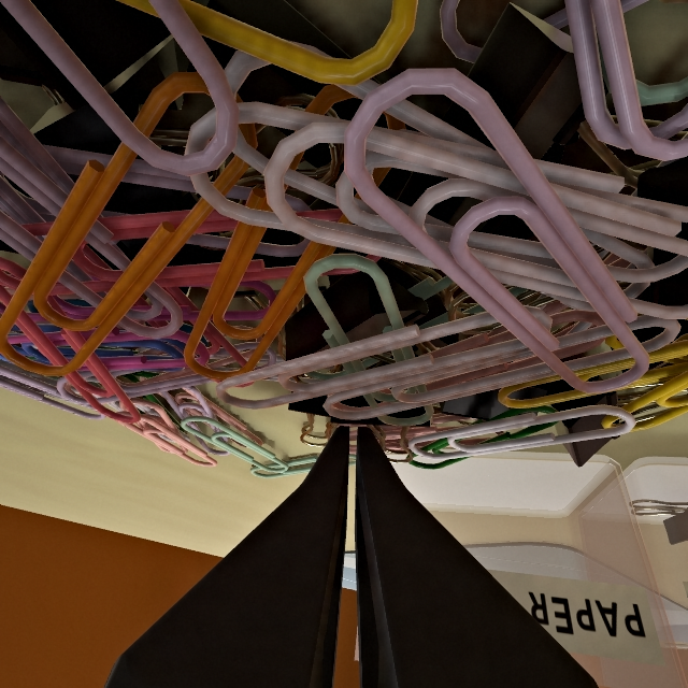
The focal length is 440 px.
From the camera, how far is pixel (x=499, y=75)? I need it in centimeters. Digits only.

3.7

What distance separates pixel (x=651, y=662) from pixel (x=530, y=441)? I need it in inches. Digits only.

2.3

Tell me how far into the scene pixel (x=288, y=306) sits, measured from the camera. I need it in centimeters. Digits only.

5.6

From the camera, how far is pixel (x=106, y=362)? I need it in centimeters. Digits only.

7.8

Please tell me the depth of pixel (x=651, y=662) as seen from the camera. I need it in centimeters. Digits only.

9.5

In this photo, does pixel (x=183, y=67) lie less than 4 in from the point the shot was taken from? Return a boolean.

true

